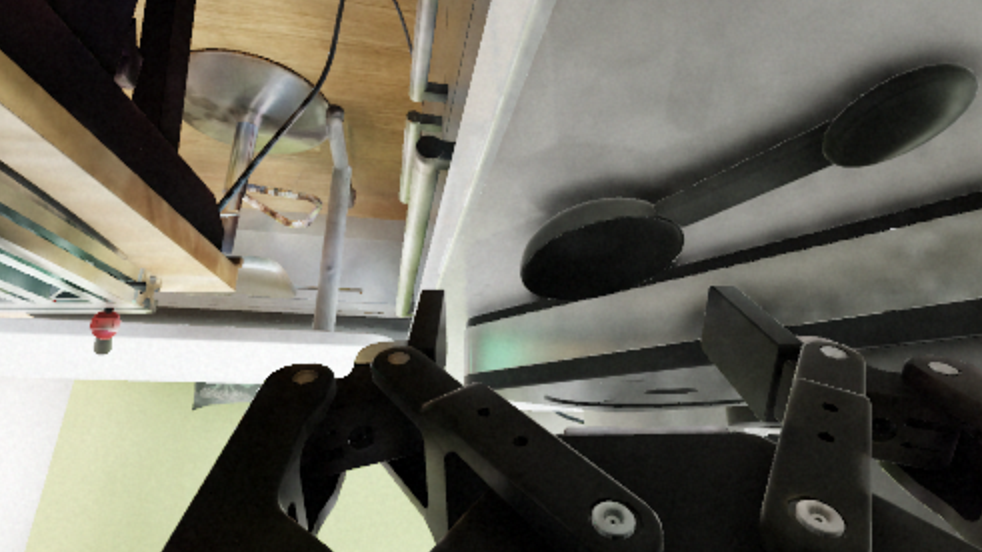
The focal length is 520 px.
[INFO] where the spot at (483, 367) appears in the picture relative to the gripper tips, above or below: below
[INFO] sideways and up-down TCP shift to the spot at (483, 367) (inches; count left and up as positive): +1.1, -2.8
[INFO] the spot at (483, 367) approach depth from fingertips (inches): 3.1
